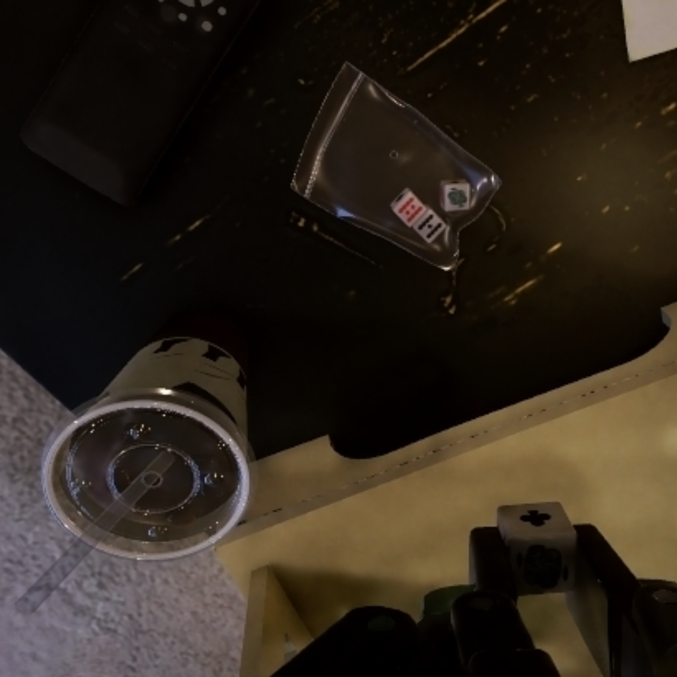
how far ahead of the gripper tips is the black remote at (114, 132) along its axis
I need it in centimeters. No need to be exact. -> About 23 centimeters, forward only.
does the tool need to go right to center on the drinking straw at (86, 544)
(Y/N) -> N
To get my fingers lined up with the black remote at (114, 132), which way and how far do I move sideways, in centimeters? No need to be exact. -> 18 centimeters left, approximately.
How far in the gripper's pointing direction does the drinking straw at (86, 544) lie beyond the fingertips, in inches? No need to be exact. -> Around 4 inches forward.
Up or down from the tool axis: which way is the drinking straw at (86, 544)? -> Move the gripper down.
